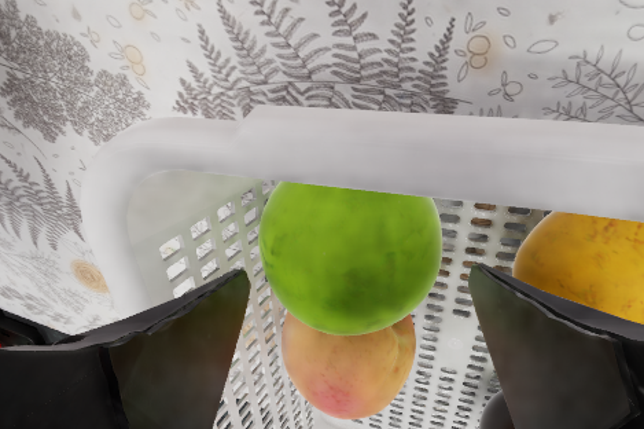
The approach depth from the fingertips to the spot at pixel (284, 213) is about 0.8 cm.
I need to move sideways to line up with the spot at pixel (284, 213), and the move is 2.7 cm to the left.
